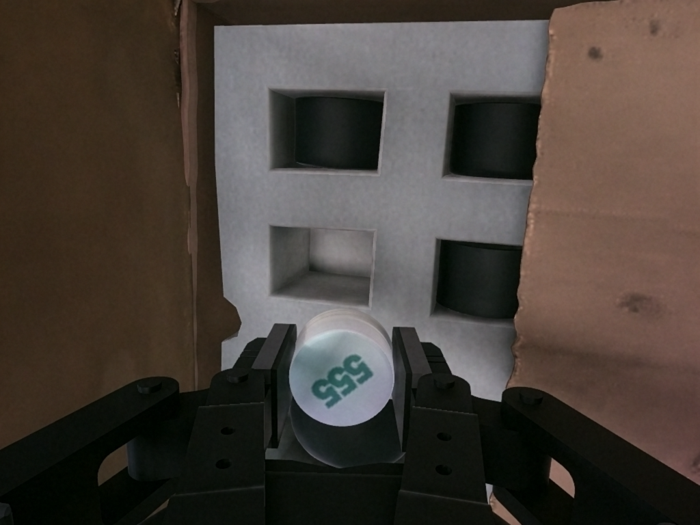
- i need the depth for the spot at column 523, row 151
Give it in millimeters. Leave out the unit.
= 213
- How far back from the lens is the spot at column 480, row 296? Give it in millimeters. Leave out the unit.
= 226
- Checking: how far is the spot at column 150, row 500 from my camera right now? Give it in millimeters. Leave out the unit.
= 100
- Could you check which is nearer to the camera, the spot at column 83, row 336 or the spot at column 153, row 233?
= spot at column 83, row 336
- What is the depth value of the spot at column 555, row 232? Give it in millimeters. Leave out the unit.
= 198
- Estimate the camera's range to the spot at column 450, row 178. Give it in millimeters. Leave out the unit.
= 217
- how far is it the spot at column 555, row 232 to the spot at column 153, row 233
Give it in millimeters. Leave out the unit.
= 179
